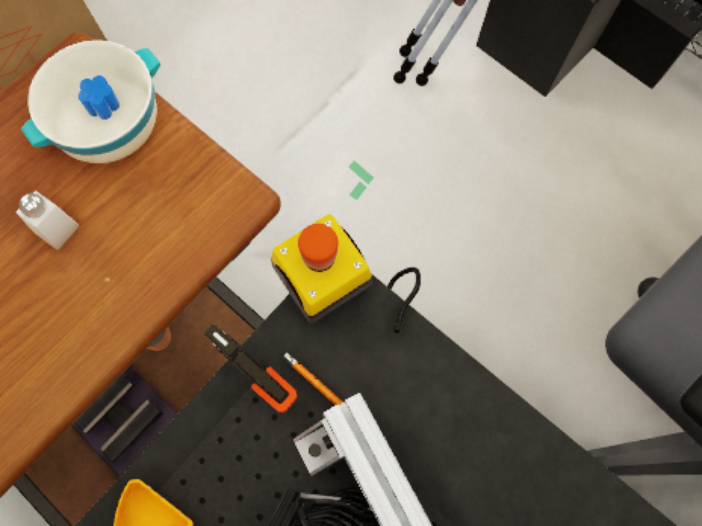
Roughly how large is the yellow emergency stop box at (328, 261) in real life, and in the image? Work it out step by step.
True size ~ 8.4 cm
Endpoints: (287, 289), (355, 244)
Size in pixels = sqrt((355 - 287)**2 + (289 - 244)**2) = 82 px
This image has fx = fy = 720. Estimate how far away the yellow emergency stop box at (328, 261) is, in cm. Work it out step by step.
Distance = focal length * true size / size in pixels = 720 * 8.4 / 82 = 73.8 cm
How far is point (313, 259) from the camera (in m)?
0.675
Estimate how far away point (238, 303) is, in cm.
143.2
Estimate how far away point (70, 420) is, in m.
0.713
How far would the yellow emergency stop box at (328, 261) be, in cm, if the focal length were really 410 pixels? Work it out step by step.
Distance = focal length * true size / size in pixels = 410 * 8.4 / 82 = 42.0 cm
